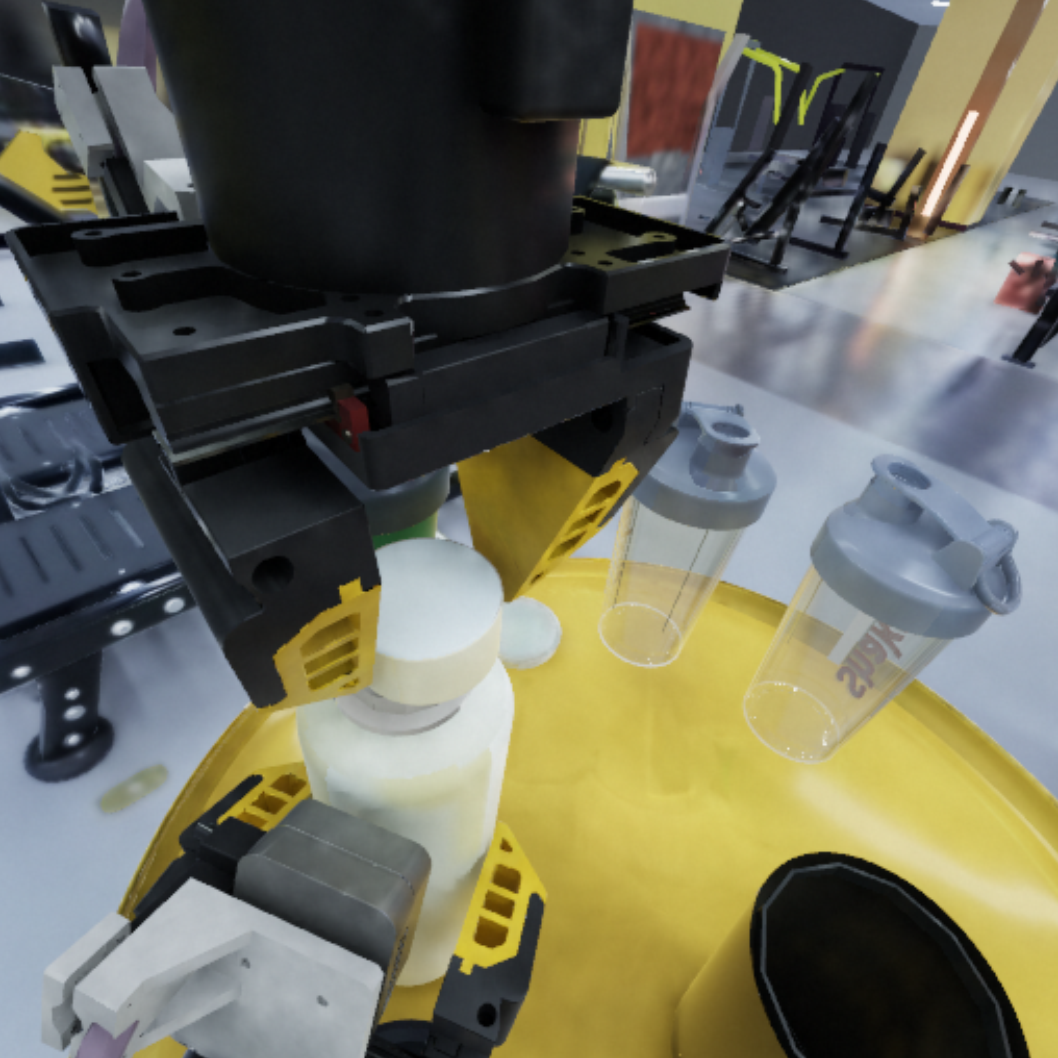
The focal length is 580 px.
By my estimate, the clear shaker located at (655,619) is 16.5 inches from the camera.
The clear shaker located at (655,619) is approximately 2.9 inches in width.
